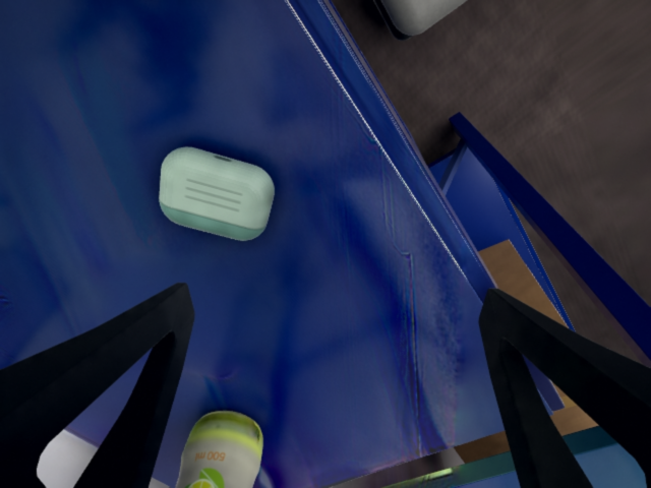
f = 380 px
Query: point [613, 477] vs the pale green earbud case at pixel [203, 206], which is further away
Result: point [613, 477]
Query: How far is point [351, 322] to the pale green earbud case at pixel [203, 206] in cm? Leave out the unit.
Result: 13.5
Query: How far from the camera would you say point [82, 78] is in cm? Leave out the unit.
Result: 19.1
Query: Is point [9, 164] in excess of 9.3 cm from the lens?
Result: yes
